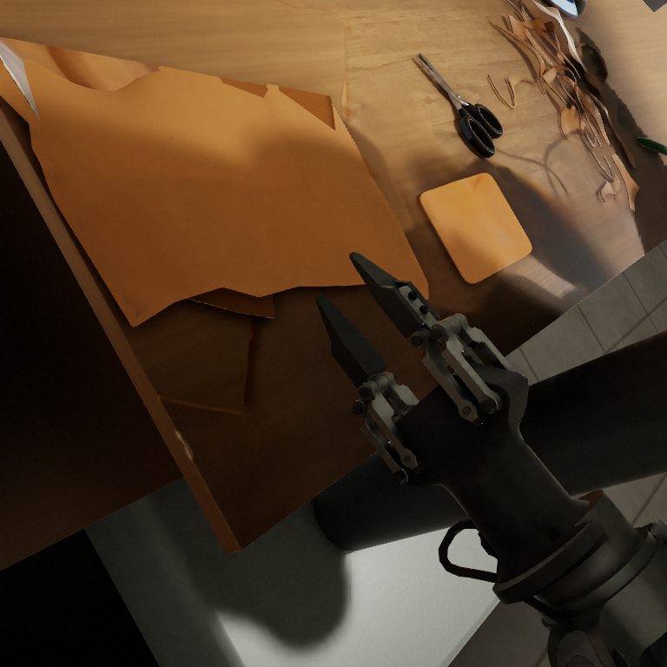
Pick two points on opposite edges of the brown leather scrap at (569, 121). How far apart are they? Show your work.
Physical size ≈ 3.1 cm
Endpoints: (562, 109), (575, 131)
Apparent size = √((575 - 562)² + (131 - 109)²) = 26 px
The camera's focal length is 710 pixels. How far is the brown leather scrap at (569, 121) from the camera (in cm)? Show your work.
Distance = focal length × physical size / apparent size = 710 × 3.1 / 26 = 84.7 cm
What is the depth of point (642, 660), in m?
0.345
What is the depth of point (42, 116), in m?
0.421
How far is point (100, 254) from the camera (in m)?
0.410
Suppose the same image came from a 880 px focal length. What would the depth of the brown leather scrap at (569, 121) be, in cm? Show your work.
Distance = focal length × physical size / apparent size = 880 × 3.1 / 26 = 104.9 cm
